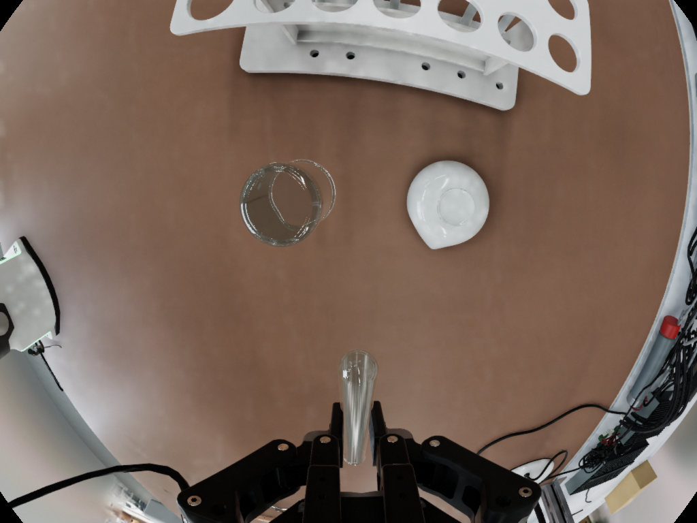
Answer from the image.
The small white bowl near (456,197) is at a depth of 0.195 m.
In camera coordinates, the grey cylinder near (642,380) has a depth of 0.266 m.
The estimated depth of the computer near (589,479) from the camera is 0.356 m.
The distance between the lens and the clear empty glass beaker near (269,214) is 0.159 m.
A string stretched from the black cord near (610,411) to the clear glass test tube near (357,362) would measure 0.552 m.
The depth of the clear glass test tube near (357,362) is 0.116 m.
